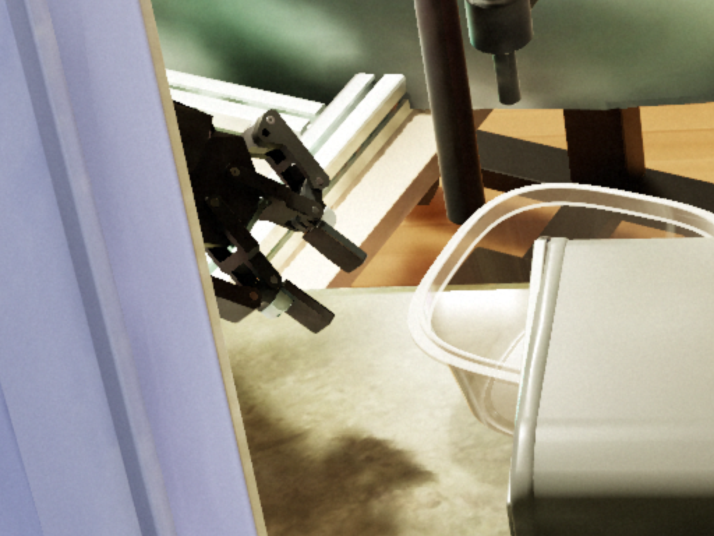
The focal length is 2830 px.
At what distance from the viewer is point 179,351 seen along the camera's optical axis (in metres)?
1.132

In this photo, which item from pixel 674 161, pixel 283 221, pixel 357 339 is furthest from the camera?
pixel 674 161

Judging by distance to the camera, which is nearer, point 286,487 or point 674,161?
point 286,487

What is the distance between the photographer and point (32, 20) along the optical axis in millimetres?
1012

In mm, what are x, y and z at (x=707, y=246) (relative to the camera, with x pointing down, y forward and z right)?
(-10, 1358, 167)

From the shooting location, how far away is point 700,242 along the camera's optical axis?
136.2 cm

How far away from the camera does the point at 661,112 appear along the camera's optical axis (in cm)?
358.0

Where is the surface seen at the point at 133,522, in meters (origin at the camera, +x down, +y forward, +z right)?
(0.104, 1.160, -0.092)

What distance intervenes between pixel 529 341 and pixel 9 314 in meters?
0.367

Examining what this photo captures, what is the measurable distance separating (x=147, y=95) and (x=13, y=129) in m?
0.063

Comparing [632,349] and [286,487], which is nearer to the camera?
[632,349]

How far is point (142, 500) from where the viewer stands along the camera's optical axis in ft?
3.805

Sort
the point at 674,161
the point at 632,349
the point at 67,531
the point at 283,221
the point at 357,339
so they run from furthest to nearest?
the point at 674,161 → the point at 357,339 → the point at 283,221 → the point at 632,349 → the point at 67,531

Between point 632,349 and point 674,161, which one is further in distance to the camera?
point 674,161

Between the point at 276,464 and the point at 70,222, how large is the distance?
2.440ft

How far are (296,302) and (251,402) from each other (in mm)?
177

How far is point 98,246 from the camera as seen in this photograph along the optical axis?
1.089 meters

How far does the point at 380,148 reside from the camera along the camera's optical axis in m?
2.259

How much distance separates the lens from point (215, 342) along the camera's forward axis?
1.130m

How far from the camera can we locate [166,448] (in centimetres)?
116.7

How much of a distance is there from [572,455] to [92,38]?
0.320 m

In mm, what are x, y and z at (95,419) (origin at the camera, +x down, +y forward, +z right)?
(59, 1108, -102)

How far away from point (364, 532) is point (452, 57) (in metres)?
0.511
